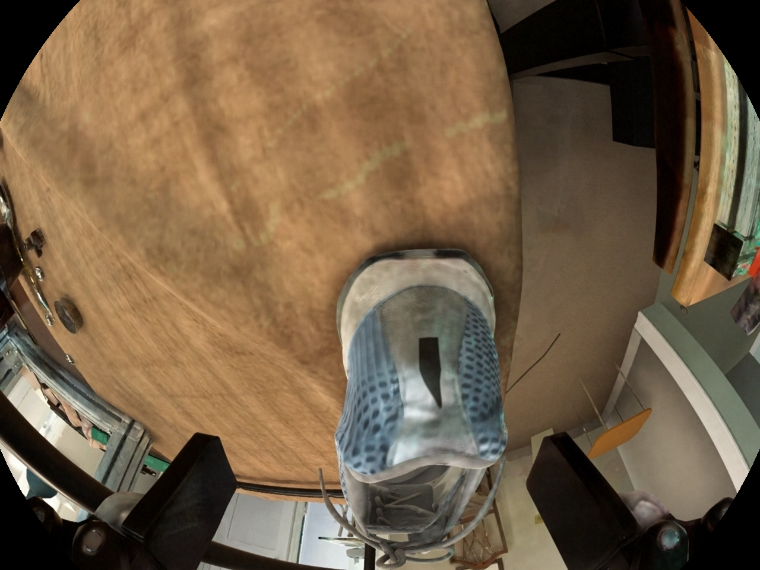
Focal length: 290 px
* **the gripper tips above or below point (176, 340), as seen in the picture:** below
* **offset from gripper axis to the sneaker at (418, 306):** right by 1 centimetre, then up by 3 centimetres
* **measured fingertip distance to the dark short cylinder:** 37 centimetres
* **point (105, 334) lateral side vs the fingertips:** left
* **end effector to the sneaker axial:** 3 centimetres
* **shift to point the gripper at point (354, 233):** left by 1 centimetre, then up by 6 centimetres
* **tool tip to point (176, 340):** 20 centimetres
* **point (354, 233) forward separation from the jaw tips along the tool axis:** 7 centimetres
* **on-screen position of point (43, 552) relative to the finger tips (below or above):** below
